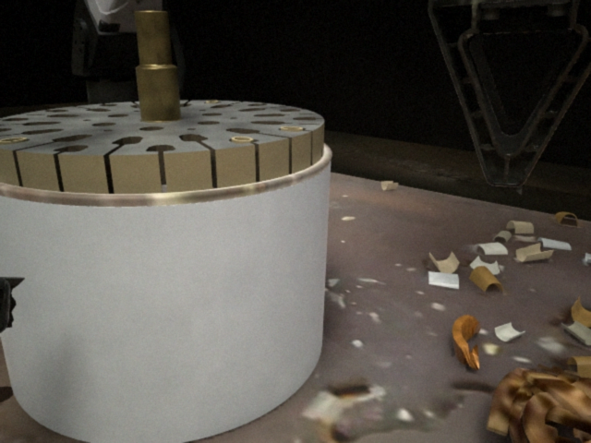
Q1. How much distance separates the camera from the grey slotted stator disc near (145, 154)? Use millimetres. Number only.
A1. 129

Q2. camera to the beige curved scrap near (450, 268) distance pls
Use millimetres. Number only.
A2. 289

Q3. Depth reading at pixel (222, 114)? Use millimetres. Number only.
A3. 197

